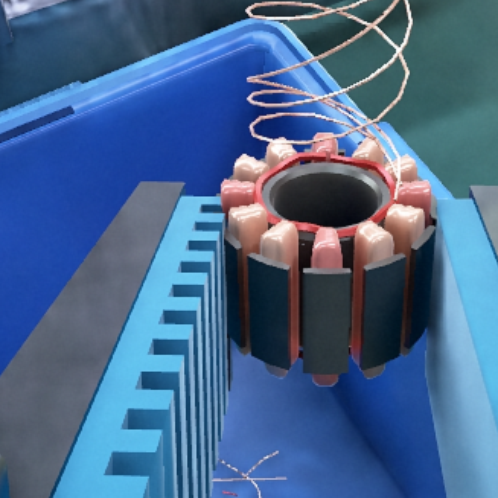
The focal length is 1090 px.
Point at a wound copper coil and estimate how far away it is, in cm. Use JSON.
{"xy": [316, 238], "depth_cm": 7.9}
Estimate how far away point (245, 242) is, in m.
0.081
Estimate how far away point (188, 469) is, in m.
0.064
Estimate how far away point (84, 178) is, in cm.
20.0
